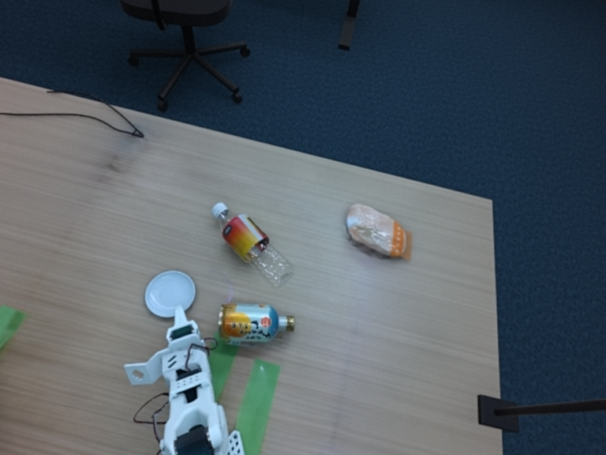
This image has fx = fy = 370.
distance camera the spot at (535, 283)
1616 millimeters
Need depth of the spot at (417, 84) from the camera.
2158 millimeters
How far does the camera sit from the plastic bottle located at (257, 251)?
708 millimeters
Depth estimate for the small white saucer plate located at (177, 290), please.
711 millimeters
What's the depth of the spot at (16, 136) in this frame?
842 millimeters
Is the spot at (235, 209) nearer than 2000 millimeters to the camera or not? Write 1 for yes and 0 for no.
1
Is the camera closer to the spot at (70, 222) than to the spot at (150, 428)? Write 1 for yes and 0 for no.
0
